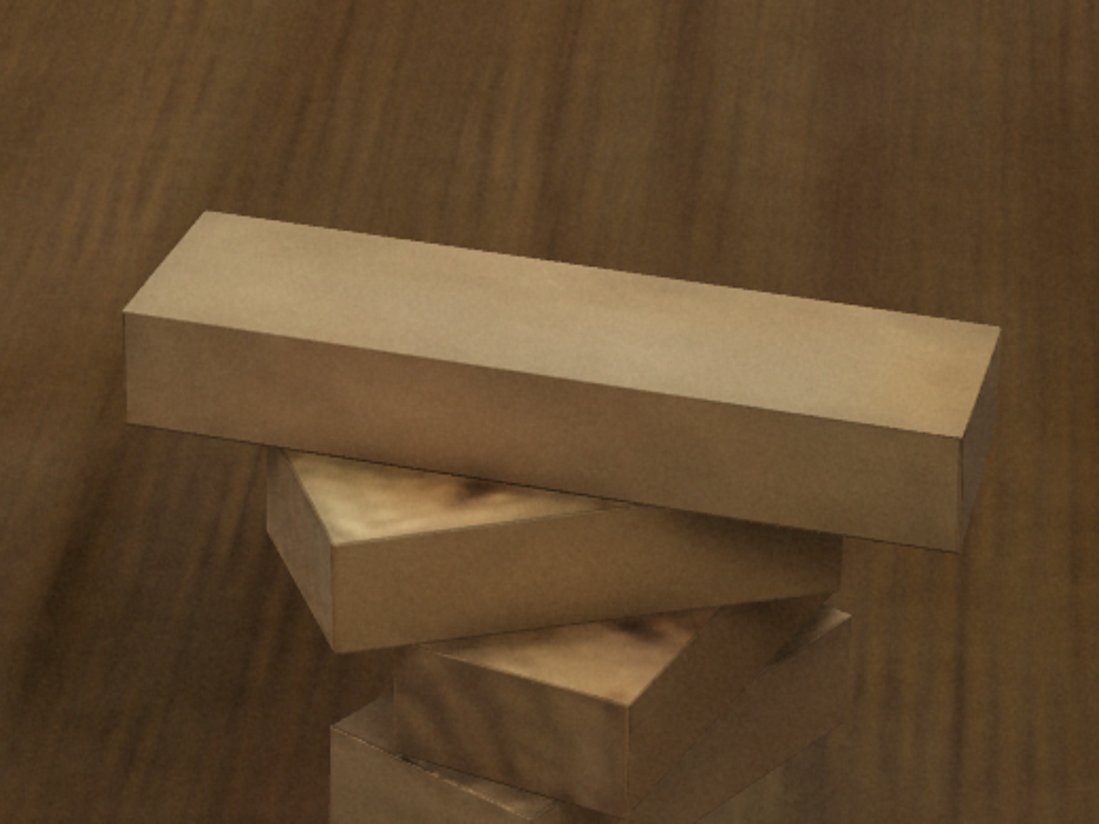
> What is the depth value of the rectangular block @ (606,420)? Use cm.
about 55 centimeters
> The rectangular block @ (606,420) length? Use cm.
about 10 centimeters
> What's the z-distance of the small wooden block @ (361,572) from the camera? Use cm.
about 55 centimeters
